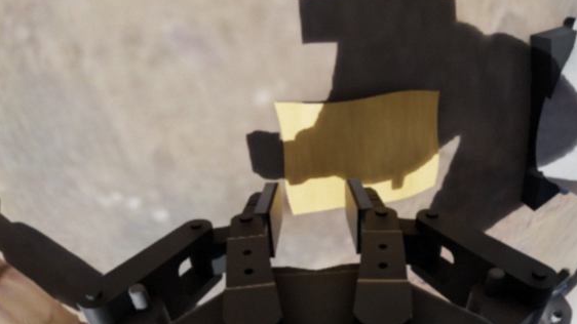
Operator: If the gripper moves 2 cm in the direction it points, is it still short of point (x=575, y=72), or not? Return a boolean.
Robot: True
Operator: If the gripper moves 2 cm in the direction it points, is it still short of point (x=434, y=104), or not? Return a boolean.
Robot: True
Operator: If the gripper moves 10 cm in the direction it points, is it still short of point (x=553, y=82), or not? Return a boolean.
Robot: False
Operator: Compute the x-y correction (end-effector frame, no approach) needed to point the gripper at point (x=434, y=104). Use cm. Roughly is fine. Answer in a sentence.
Robot: Pointing the fingers straight at point (x=434, y=104) calls for a shift of 8 cm to the right and 4 cm up.
Operator: Gripper-to-point (x=553, y=82) alignment offset, please. Use cm. Roughly is fine. Answer in a sentence.
Robot: The lateral and vertical move bringing the gripper in line with point (x=553, y=82) is 19 cm to the right and 6 cm up.
Operator: Say the move that gets the fingers lined up with point (x=575, y=72). Use cm. Roughly is fine. Answer in a sentence.
Robot: Aiming the tool tip at point (x=575, y=72) without moving forward requires 21 cm to the right and 7 cm up.
